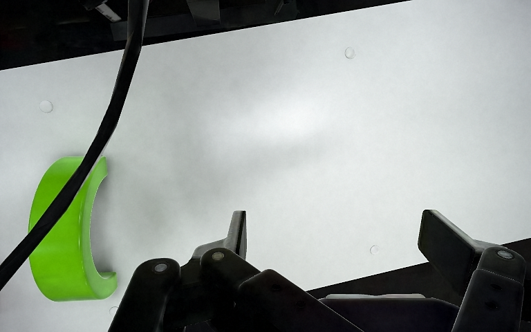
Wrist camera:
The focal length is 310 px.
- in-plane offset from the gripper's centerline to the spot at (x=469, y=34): 18.2 cm right / 10.6 cm up
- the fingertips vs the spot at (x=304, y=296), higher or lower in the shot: higher
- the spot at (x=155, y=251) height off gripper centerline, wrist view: 11.6 cm down
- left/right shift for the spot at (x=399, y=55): 10.8 cm right
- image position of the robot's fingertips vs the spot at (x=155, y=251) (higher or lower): higher
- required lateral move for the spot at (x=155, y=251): left
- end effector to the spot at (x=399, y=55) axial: 19.6 cm
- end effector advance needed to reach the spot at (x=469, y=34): 20.6 cm
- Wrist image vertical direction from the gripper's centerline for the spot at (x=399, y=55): up
